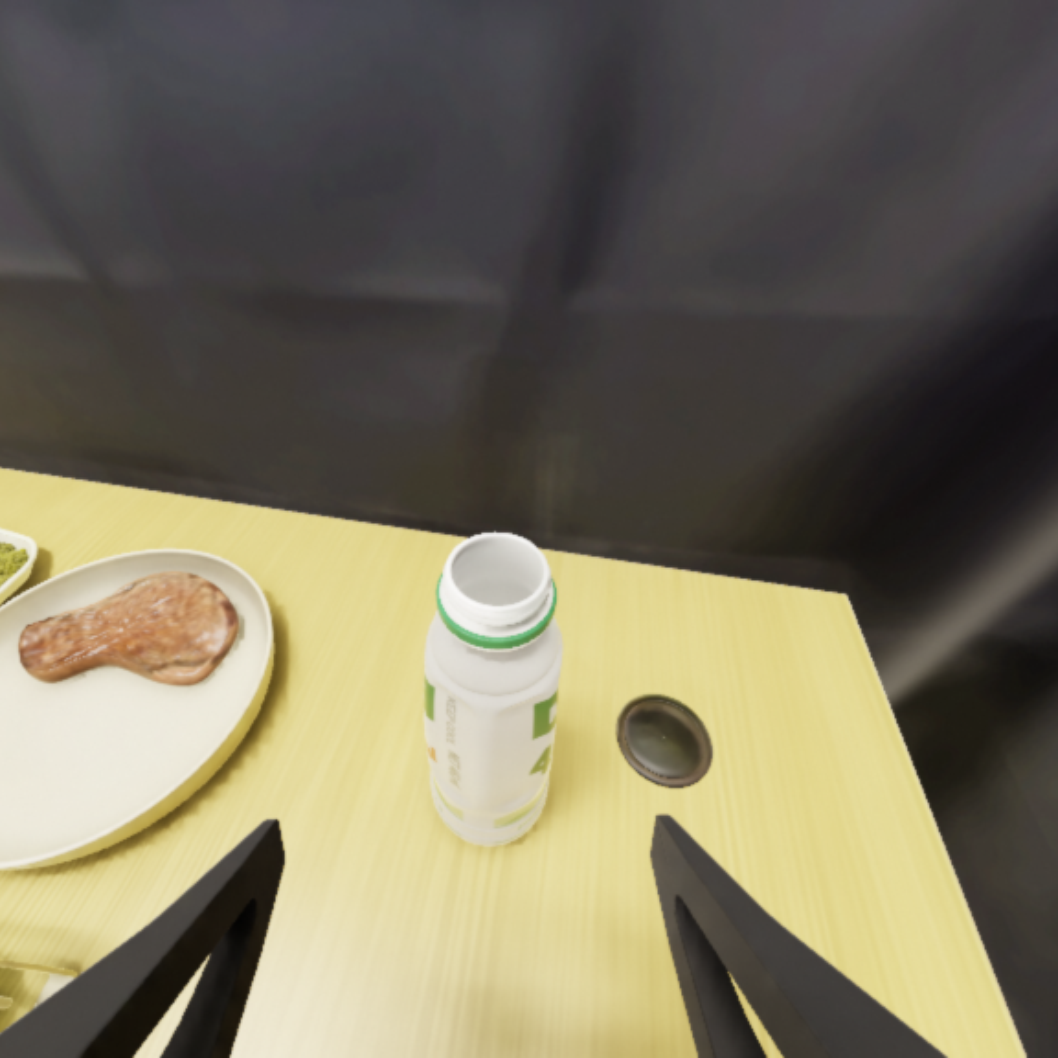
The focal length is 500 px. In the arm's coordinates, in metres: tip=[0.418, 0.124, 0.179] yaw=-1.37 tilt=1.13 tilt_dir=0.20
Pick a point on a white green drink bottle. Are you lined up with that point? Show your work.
White green drink bottle: pixel (491, 693)
Where the gripper would land if it went straight down: (472, 944)
Offset right in the image ≈ 0.006 m
Offset up in the image ≈ 0.050 m
Image right, in the arm's axes = (cos(yaw), sin(yaw)) = (cos(-1.37), sin(-1.37)) = (0.199, -0.980)
Image up, in the arm's axes = (-sin(yaw), cos(yaw)) = (0.980, 0.199)
Move = offset right * image right + offset up * image up = 0.006 * (0.199, -0.980) + 0.050 * (0.980, 0.199) = (0.050, 0.004) m
New position = tip + move = (0.418, 0.124) + (0.050, 0.004) = (0.468, 0.128) m
Length of the move = sqrt(0.050^2 + 0.004^2) = 0.050 m
Lined up (within 0.02 m)? 0.050 >= 0.02, so no
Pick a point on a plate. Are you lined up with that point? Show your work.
Plate: pixel (48, 757)
Where the gripper would land if it went straight down: (472, 944)
Offset right in the image ≈ -0.260 m
Offset up in the image ≈ 0.088 m
Image right, in the arm's axes = (cos(yaw), sin(yaw)) = (cos(-1.37), sin(-1.37)) = (0.199, -0.980)
Image up, in the arm's axes = (-sin(yaw), cos(yaw)) = (0.980, 0.199)
Move = offset right * image right + offset up * image up = -0.260 * (0.199, -0.980) + 0.088 * (0.980, 0.199) = (0.034, 0.272) m
New position = tip + move = (0.418, 0.124) + (0.034, 0.272) = (0.452, 0.396) m
Length of the move = sqrt(0.034^2 + 0.272^2) = 0.274 m
Lined up (within 0.02 m)? 0.274 >= 0.02, so no
